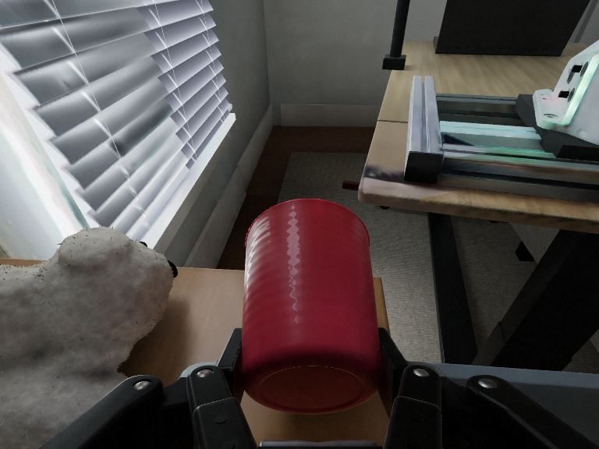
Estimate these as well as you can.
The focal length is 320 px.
**Actual length of the red cup located at (326, 344), please.**
9.8 centimetres

**Width across the red cup located at (326, 344), please.**
5.7 centimetres

